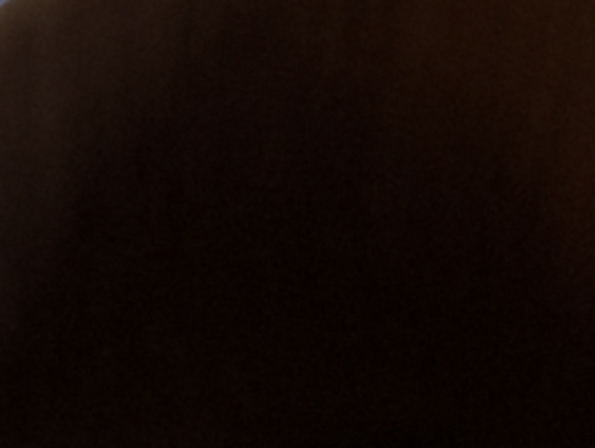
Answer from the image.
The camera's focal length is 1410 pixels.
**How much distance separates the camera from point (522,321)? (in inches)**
The depth is 5.3 inches.

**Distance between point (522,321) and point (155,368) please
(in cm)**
Around 3.6 centimeters.

